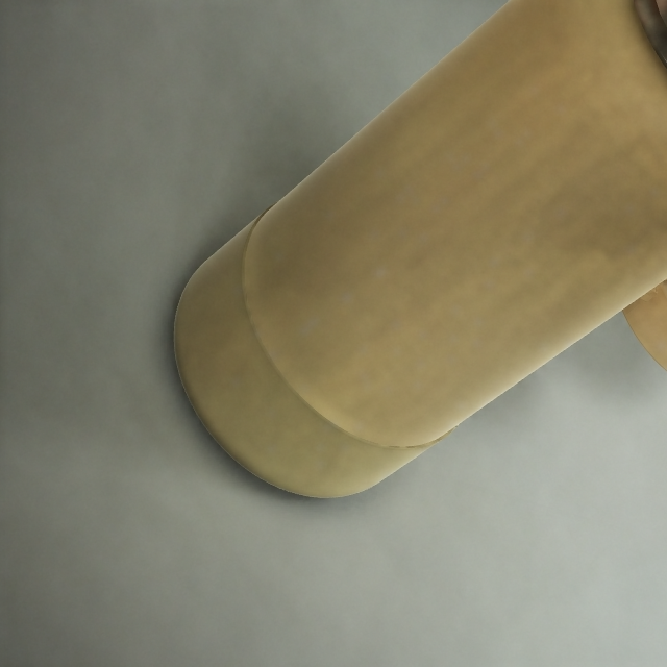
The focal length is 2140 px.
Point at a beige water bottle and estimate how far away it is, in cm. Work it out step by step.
Pixel: (507, 192)
Opposite edges: (429, 70), (606, 319)
Size in pixels = sqrt((606 - 429)^2 + (319 - 70)^2) = 305 px
Actual size: about 8.7 cm
Depth = focal length * actual size / size in pixels = 2140 * 8.7 / 305 = 61.0 cm
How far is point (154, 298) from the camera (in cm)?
68.7
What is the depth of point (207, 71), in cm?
75.6
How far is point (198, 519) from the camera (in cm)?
65.5
